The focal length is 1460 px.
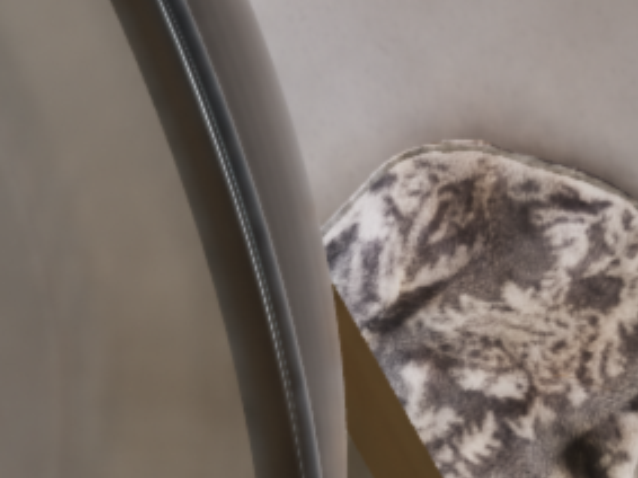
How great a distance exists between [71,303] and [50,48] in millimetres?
39

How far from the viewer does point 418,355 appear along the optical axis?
0.673 meters

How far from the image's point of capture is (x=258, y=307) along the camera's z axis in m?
0.146

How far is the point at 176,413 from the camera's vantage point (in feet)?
0.750

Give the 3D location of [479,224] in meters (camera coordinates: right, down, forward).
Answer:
(0.072, -0.007, 0.657)

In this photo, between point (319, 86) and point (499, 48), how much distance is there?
0.339ft

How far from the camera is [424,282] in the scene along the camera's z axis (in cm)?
66.9

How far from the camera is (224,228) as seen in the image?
0.475 ft

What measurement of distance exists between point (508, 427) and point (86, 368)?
474 millimetres

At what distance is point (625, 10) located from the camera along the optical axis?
611mm

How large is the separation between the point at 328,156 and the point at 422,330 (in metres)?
0.110

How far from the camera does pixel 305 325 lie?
17.0 centimetres

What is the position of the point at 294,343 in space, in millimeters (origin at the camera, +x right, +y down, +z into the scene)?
(-3, 11, 148)

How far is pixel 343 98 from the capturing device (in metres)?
0.709
